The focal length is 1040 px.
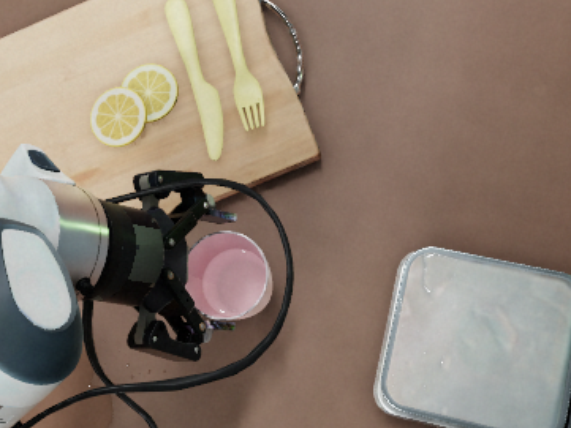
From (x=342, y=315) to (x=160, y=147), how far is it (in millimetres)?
232

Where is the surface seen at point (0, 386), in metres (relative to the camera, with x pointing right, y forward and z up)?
(-0.163, 0.585, -0.099)

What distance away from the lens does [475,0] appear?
0.97 metres

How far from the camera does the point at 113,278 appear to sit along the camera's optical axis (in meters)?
0.74

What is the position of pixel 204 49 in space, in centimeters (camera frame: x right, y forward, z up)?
(-7.8, 98.7, 15.8)

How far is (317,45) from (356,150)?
11.2cm

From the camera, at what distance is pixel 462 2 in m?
0.97

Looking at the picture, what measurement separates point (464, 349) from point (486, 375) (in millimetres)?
27

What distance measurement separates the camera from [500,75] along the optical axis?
953 mm

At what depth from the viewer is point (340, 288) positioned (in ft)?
3.08

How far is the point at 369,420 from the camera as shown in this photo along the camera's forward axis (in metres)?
0.91

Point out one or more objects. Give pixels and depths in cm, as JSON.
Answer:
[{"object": "silver kitchen scale", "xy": [514, 346], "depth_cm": 87.0}, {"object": "yellow knife", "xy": [212, 138], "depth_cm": 96.4}, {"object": "wooden cutting board", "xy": [46, 87], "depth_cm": 100.6}, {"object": "yellow fork", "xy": [245, 89], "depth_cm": 96.9}]

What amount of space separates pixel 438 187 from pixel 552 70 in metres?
0.15

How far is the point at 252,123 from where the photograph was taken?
0.95 m

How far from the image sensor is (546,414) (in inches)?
33.72
